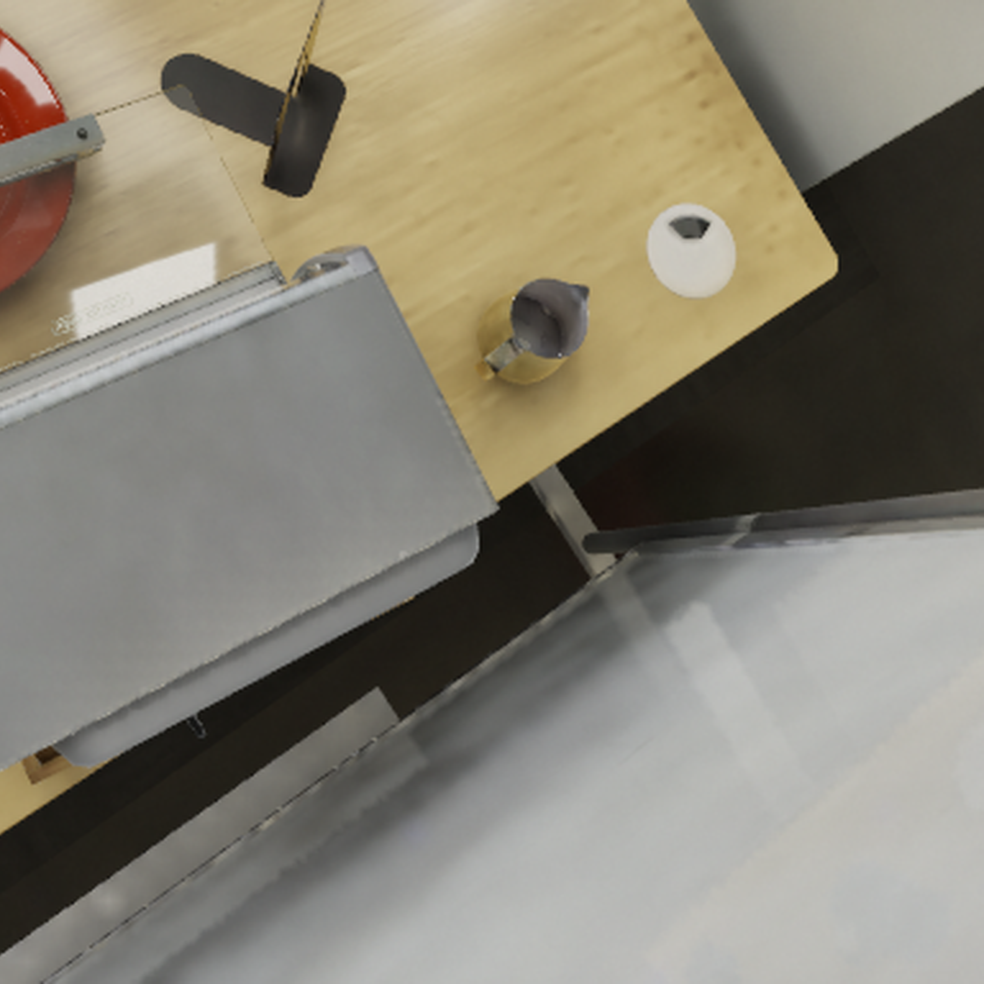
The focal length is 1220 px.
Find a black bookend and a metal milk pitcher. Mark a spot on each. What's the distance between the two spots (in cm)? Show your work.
Black bookend: pixel (267, 121), depth: about 102.6 cm
Metal milk pitcher: pixel (531, 319), depth: about 108.9 cm
Offset in the image plane: about 27.1 cm
Depth offset = 108.9 - 102.6 = 6.3 cm
Straight-line distance = sqrt(offset in the image plane^2 + depth offset^2) = sqrt(27.1^2 + 6.3^2) = 27.8 cm
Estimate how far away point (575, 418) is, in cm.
109.5
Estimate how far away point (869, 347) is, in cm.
207.3
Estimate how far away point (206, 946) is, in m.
1.089
